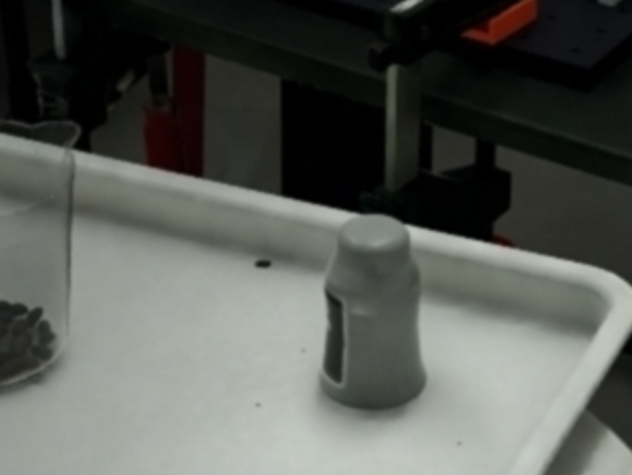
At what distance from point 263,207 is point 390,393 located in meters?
0.129

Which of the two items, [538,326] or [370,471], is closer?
[370,471]

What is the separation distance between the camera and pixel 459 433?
2.870 ft

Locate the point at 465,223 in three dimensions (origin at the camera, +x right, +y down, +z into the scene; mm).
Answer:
(70, -7, 1055)

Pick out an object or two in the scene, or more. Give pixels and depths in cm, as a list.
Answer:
- small gray container (360, 316): 86.9 cm

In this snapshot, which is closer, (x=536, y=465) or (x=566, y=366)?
(x=536, y=465)

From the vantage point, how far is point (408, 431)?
876 millimetres

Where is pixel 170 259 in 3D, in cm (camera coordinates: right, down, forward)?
(-6.3, 1.0, 98.8)

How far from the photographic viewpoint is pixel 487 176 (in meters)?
1.062

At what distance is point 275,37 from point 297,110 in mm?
103

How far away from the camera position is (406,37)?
96.7 centimetres

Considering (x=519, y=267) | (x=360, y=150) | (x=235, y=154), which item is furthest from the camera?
(x=235, y=154)

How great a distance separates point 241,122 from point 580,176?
1.344 feet

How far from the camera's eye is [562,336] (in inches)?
36.69

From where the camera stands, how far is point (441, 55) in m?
1.038

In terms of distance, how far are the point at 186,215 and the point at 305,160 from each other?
17.7cm

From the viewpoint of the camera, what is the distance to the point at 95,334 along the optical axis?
0.937 meters

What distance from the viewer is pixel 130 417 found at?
2.908ft
